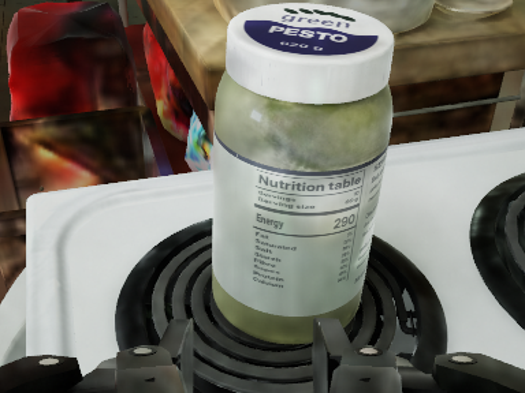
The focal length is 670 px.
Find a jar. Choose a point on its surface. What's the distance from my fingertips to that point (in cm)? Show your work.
Where the fingertips would meet: pixel (253, 354), depth: about 18.5 cm
Jar: pixel (274, 204), depth: about 30.3 cm
Ahead = object depth - fingertip depth = 30.3 - 18.5 = 11.8 cm
Right of the fingertips: about 1.0 cm
Down from the fingertips: about -4.0 cm
Total distance = sqrt(ahead^2 + right^2 + down^2) = sqrt(11.8^2 + 1.0^2 + (-4.0)^2) = 12.5 cm
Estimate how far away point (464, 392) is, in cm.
12.6
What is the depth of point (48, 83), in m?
0.943
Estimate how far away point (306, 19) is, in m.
0.310
